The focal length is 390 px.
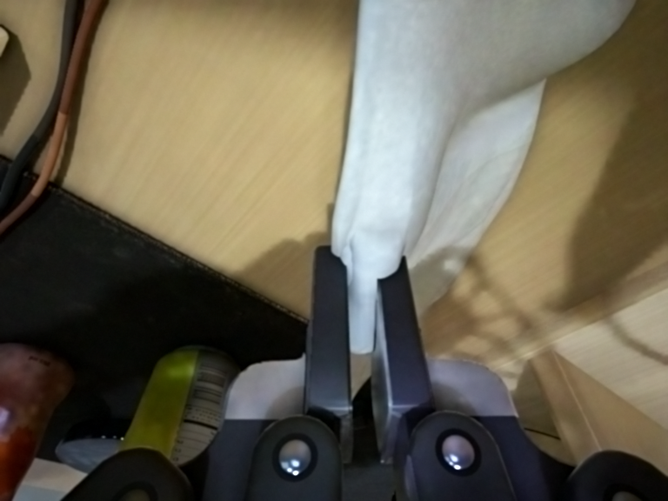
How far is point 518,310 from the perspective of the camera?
27.3 centimetres

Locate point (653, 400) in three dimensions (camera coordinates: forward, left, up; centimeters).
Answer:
(33.6, -27.3, -12.8)

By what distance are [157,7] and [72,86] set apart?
1.93 inches

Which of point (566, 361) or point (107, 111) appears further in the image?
point (566, 361)

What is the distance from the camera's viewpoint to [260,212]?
21.2cm

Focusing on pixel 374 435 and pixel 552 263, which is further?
pixel 374 435

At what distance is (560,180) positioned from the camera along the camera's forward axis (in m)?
0.20

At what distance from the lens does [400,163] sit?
7.0 cm

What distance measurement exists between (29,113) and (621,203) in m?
0.29

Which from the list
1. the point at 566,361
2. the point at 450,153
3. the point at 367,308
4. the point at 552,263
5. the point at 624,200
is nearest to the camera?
the point at 367,308

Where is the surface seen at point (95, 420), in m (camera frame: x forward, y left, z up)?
(0.373, 0.227, -0.161)

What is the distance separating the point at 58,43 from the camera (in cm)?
15.4

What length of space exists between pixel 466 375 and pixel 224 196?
0.17 m

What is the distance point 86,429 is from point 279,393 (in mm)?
405

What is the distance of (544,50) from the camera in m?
0.09

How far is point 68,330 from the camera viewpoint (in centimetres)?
27.8

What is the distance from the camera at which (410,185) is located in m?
0.07
